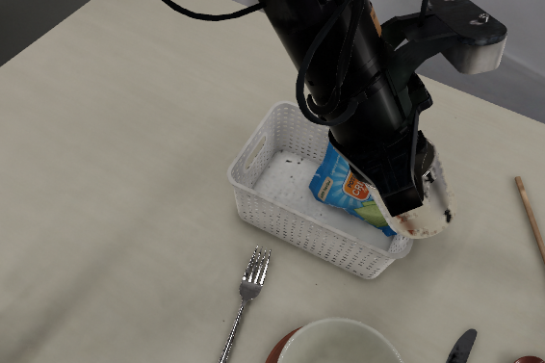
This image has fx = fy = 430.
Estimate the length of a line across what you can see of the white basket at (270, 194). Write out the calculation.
Physical span ≈ 22.3 cm
Opposite edges: (245, 144), (403, 257)
Span in the image = √((403 - 245)² + (257 - 144)²) = 194 px
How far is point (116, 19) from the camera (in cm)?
77.2
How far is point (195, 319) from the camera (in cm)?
49.7
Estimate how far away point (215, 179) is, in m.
0.60
